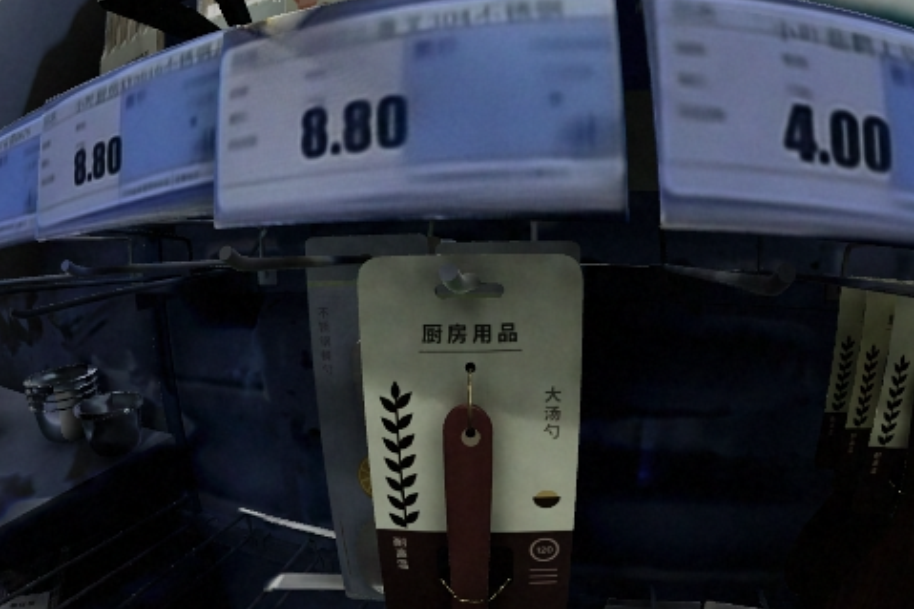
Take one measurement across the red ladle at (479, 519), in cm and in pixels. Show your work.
True span ≈ 7.0 cm
Edge pixels: (376, 519), (574, 519)
Span in the image = 574 − 376 = 198 px
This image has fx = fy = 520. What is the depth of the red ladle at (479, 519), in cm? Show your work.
Distance from the camera = focal length × true span / span in the image = 520 × 7.0 / 198 = 18.4 cm
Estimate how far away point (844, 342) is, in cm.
29.6
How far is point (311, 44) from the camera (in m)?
0.088
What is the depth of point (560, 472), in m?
0.170
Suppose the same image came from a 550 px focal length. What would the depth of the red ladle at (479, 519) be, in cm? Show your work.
Distance from the camera = focal length × true span / span in the image = 550 × 7.0 / 198 = 19.4 cm
